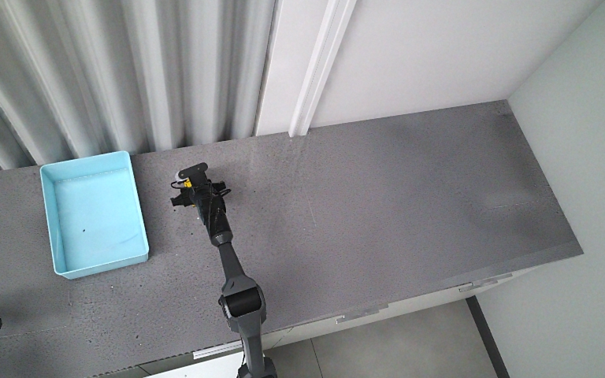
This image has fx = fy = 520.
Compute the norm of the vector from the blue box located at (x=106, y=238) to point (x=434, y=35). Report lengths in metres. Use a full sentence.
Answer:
In the real scene, the blue box located at (x=106, y=238) and point (x=434, y=35) are separated by 1.08 m, point to point.
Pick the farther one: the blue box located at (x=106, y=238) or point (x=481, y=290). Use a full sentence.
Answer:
Given the blue box located at (x=106, y=238) and point (x=481, y=290), the farther one from the lens is point (x=481, y=290).
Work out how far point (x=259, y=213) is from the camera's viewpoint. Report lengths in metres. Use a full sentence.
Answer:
From where the picture was taken, point (x=259, y=213) is about 1.60 m away.
